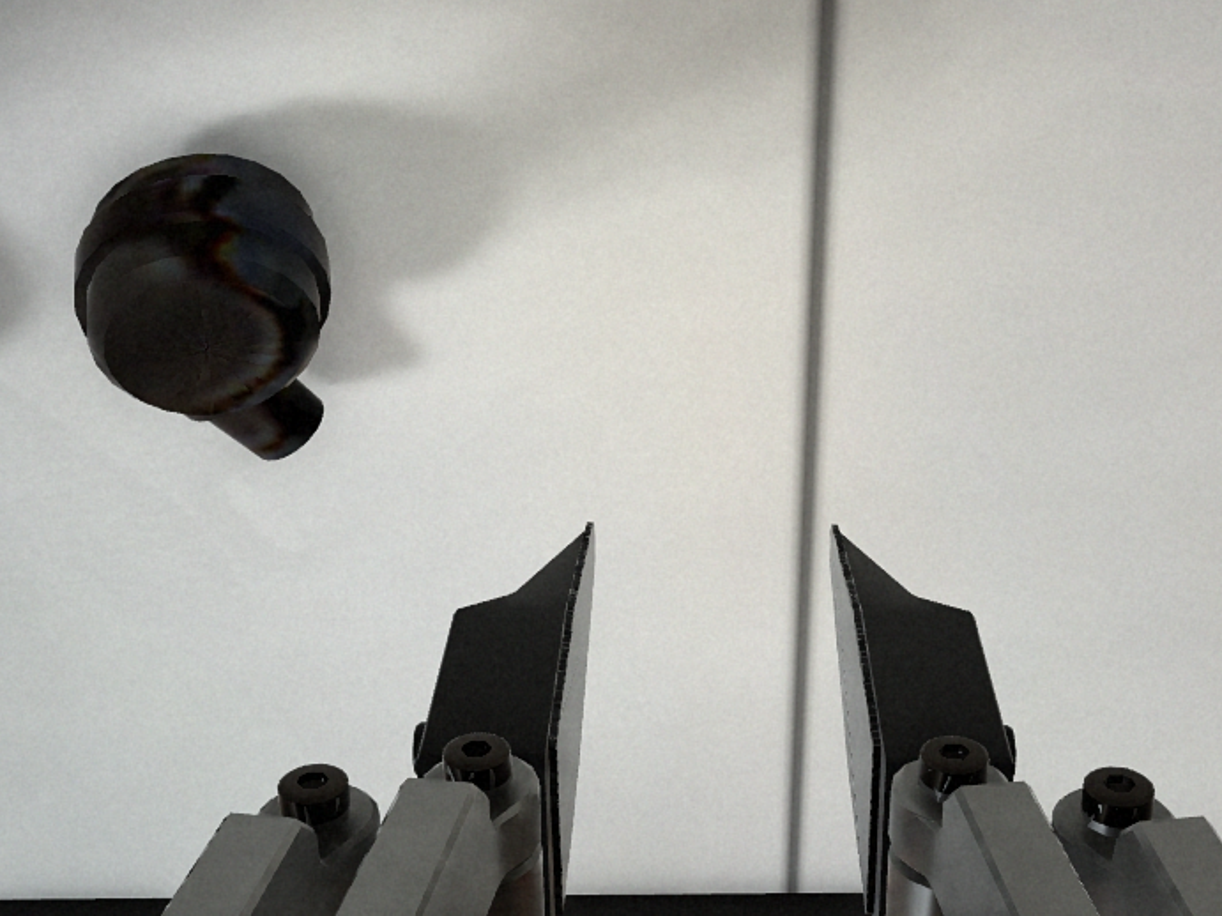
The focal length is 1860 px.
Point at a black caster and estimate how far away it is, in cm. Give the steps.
Pixel: (175, 287)
Endpoints: (193, 420), (210, 154)
Span in pixels = sqrt((210 - 193)^2 + (420 - 154)^2) = 267 px
Real span ≈ 4.5 cm
Distance = focal length * real span / span in pixels = 1860 * 4.5 / 267 = 31.3 cm
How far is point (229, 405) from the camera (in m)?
0.31
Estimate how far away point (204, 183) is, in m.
0.30
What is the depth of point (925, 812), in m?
0.15
